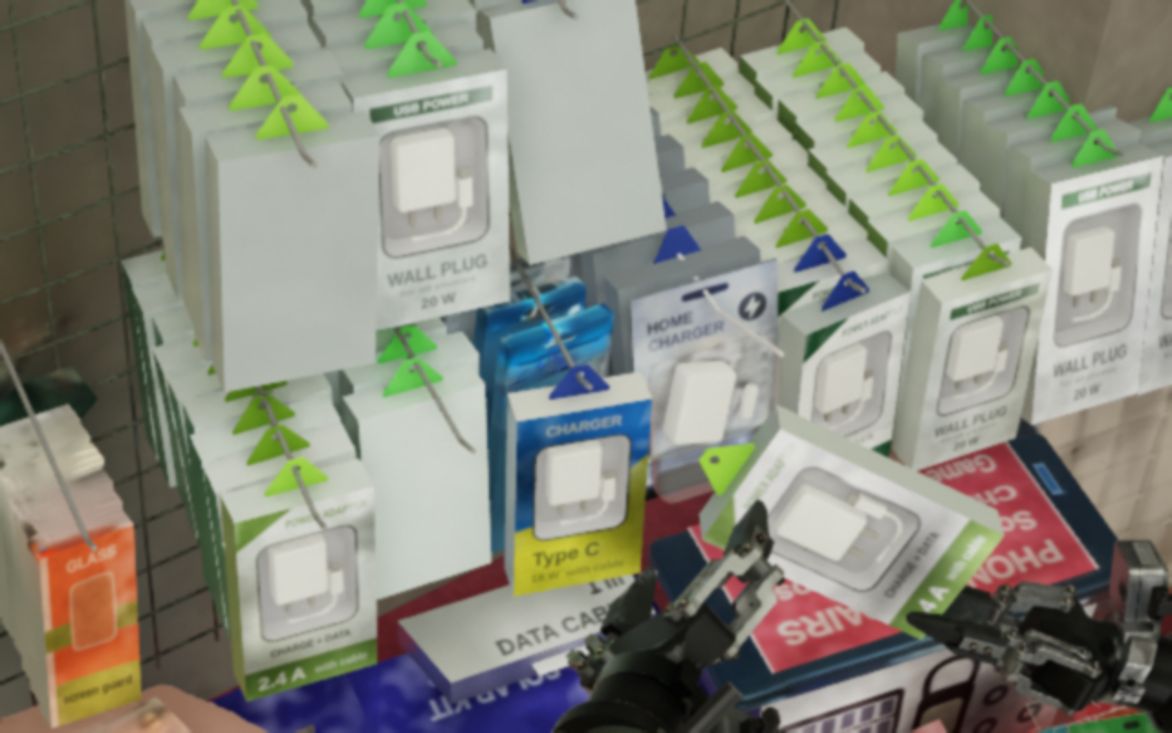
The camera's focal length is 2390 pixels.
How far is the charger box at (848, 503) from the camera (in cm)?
150.0
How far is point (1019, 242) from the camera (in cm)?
167.6
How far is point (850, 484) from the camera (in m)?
1.43
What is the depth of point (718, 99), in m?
1.74
